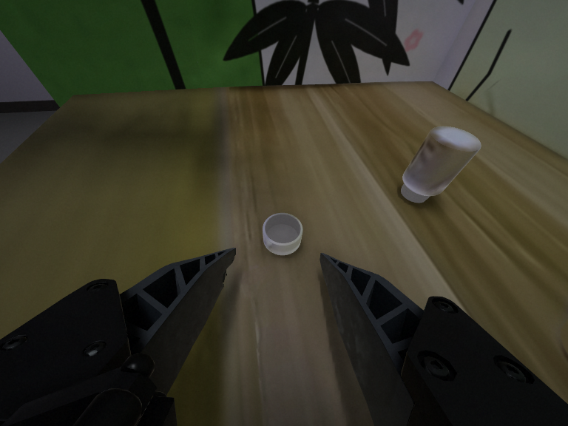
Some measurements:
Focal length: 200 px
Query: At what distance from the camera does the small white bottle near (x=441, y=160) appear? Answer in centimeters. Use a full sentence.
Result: The small white bottle near (x=441, y=160) has a depth from the camera of 14.1 cm.
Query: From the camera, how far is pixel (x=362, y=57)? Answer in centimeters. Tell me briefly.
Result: Pixel (x=362, y=57) has a depth from the camera of 33.0 cm.
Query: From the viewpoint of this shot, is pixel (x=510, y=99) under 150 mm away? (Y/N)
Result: N
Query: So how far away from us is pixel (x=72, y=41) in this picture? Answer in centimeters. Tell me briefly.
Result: Along the camera's viewing axis, pixel (x=72, y=41) is 25.0 cm out.
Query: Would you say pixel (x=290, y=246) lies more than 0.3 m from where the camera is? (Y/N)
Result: N
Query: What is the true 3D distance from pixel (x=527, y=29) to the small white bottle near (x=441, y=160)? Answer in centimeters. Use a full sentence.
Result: The segment joining pixel (x=527, y=29) and the small white bottle near (x=441, y=160) has a length of 28.8 cm.
